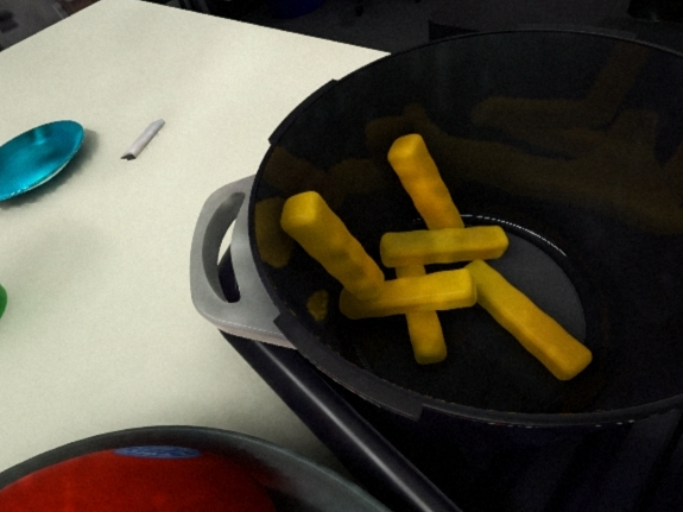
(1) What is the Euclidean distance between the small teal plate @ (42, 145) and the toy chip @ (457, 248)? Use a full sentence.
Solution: The actual distance between the small teal plate @ (42, 145) and the toy chip @ (457, 248) is close to 14.3 in.
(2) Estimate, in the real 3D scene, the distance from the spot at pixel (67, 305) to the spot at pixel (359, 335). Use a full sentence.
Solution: The segment joining the spot at pixel (67, 305) and the spot at pixel (359, 335) has a length of 6.8 in.
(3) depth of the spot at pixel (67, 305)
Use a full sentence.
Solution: The spot at pixel (67, 305) is at a depth of 7.9 in.
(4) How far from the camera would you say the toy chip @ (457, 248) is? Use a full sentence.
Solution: The depth at the toy chip @ (457, 248) is 5.4 in.
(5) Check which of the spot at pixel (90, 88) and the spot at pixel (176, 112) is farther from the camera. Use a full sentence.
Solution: Between the spot at pixel (90, 88) and the spot at pixel (176, 112), the greater distance from the camera belongs to the spot at pixel (90, 88).
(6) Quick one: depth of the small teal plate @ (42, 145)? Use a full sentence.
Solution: Measured from the camera, the small teal plate @ (42, 145) is 12.3 in away.
